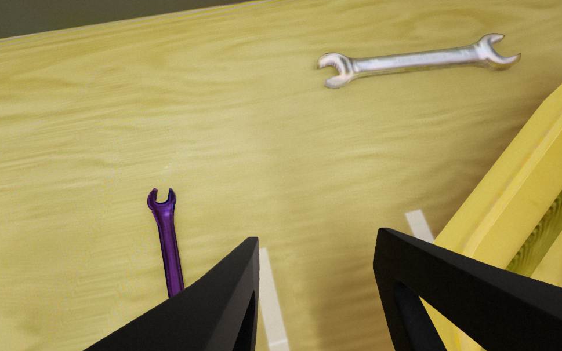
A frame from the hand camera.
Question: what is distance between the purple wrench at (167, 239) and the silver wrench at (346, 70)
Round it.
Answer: 0.17 meters

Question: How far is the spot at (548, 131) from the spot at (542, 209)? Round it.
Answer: 0.08 meters

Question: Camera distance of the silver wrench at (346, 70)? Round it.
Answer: 0.21 meters

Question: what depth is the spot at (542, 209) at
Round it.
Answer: 0.17 meters

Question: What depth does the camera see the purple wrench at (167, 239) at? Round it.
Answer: 0.17 meters

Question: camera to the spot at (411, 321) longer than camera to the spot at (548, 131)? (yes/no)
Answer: no

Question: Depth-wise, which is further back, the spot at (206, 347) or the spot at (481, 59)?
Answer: the spot at (481, 59)

